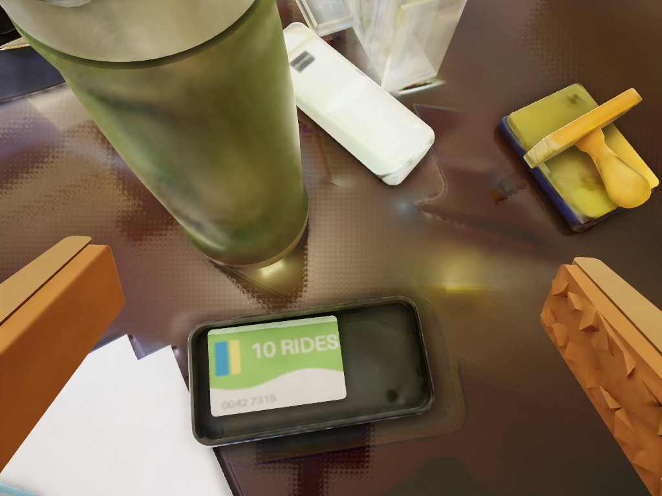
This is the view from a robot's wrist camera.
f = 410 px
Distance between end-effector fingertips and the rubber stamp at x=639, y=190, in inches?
Roughly 11.3 inches.
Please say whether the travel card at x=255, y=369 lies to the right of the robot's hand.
No.
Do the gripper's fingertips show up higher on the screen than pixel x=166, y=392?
Yes.
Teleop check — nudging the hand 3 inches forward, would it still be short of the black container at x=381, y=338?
Yes.
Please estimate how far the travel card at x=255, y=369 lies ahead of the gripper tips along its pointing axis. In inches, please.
About 4.9 inches.
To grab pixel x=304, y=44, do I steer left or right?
Left, judging by the image.
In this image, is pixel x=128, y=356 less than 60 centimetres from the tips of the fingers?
Yes.
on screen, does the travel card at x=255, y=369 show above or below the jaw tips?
The travel card at x=255, y=369 appears below the jaw tips in the photo.
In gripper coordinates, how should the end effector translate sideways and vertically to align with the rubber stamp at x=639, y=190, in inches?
Shift 7.8 inches to the right and 2.4 inches down.
